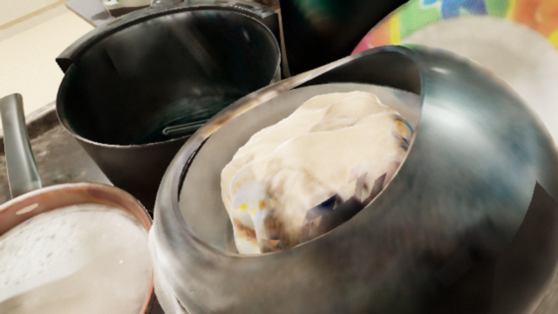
Prompt: camera to the point at (459, 274) distance pls
Answer in inches. Answer in a sentence.
Response: I'd estimate 4.3 inches.

Prompt: How far is the point at (293, 120) from where the picture was taken? Answer in inches. Tell me briefly.
Response: Approximately 8.0 inches.

Prompt: What's the front-to-back distance from the point at (536, 274) to the point at (195, 3), relative to the camera? Answer in inches. Tell me briefly.
Response: Roughly 12.8 inches farther from the camera.

Prompt: Checking: how far is the point at (325, 85) from my camera right now? Answer in inches. Tell me briefly.
Response: 10.1 inches or so.

Prompt: Any idea how far the point at (293, 120) is from the point at (325, 85)? Answer in inches. Tell me briefly.
Response: Close to 2.6 inches.

Prompt: Straight-line distance, the point at (540, 205) to the point at (346, 17)? Answer in inches. Tell me briefly.
Response: Just about 12.3 inches.

Prompt: Estimate the camera's range to the point at (540, 205). Answer in inches. Tell me briefly.
Response: 4.9 inches, roughly.

Prompt: Please determine how far apart the point at (195, 3) and the point at (459, 274) are. Answer in inches. Tell me briefly.
Response: 16.9 inches

